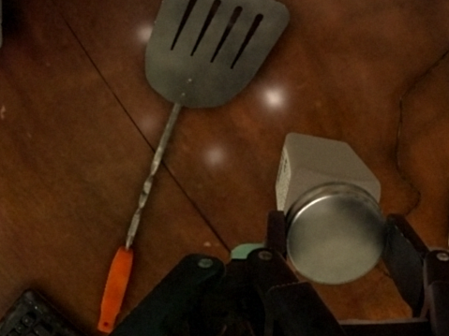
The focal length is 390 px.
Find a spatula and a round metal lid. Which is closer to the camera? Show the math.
Spatula: at (209, 89), depth ~ 23.9 cm
Round metal lid: at (333, 232), depth ~ 15.3 cm
Comparison: 15.3 < 23.9
Closer: round metal lid
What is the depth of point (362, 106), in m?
0.250
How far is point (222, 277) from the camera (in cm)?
11.4
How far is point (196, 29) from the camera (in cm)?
20.9
